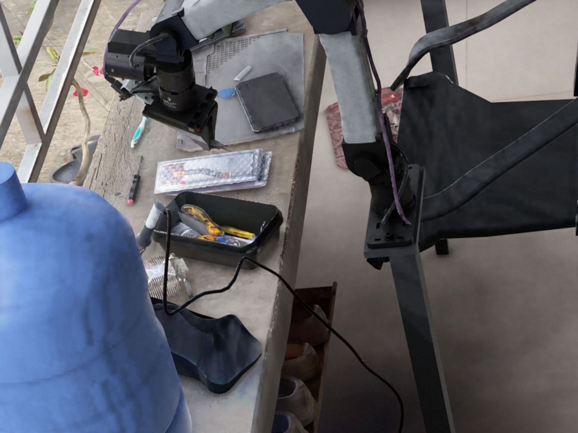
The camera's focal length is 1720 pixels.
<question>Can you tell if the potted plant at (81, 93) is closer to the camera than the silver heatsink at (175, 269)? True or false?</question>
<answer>False.</answer>
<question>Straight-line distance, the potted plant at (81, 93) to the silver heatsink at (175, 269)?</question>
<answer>0.99 m.</answer>
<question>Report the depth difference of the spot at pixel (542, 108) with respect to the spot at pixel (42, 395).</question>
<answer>1.05 m.</answer>
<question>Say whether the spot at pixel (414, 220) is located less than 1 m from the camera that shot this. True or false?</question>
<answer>False.</answer>
